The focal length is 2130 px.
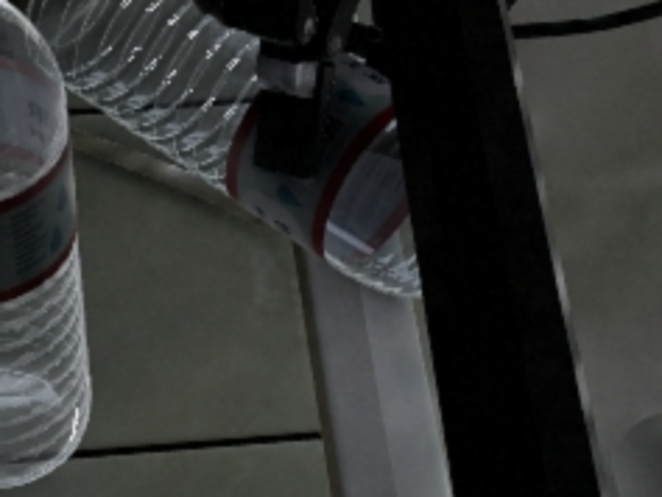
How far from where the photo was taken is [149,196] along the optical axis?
2.537 feet

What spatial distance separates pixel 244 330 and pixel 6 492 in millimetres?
103

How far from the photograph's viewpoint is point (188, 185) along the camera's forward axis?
2.517 feet

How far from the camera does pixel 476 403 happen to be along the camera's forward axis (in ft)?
1.073

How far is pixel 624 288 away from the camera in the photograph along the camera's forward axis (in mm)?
1092

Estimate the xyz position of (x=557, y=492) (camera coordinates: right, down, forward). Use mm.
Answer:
(33, 36, 313)

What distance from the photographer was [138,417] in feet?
2.322

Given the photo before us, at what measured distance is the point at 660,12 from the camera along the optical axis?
0.756 metres

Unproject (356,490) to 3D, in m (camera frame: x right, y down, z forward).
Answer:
(0.008, 0.079, 0.692)

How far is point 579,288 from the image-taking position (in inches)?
42.89

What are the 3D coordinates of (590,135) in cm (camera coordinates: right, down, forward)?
(13.4, -5.8, 110.9)

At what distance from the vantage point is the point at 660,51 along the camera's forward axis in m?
1.079

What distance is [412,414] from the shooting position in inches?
28.19
